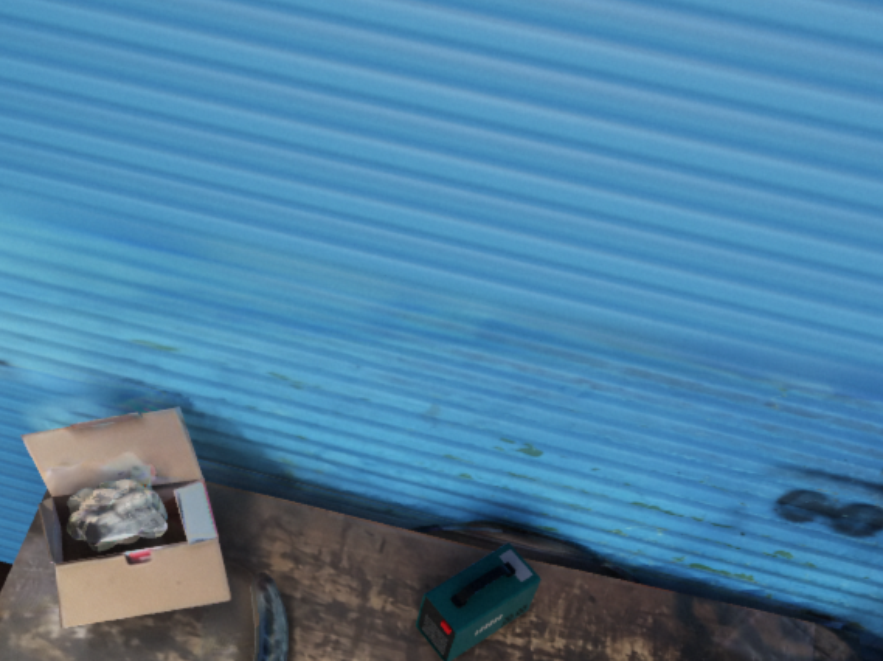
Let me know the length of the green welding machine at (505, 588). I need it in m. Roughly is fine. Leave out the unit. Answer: 0.3
